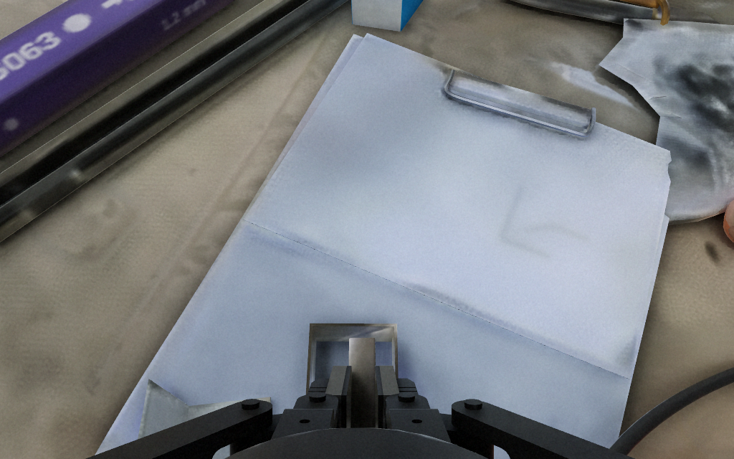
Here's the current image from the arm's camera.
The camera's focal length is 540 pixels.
> Where's the metal tube offcut located at column 315, row 336 relative to the claw, left or right?
left
> Along the approach axis only, how far from the fingertips to the metal tube offcut located at column 315, row 336?
7.0 cm
> whats the distance to the black rail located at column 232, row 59 from the gripper fingers
25.9 cm
> Left of the end effector or right of it, where's the black cable?
right
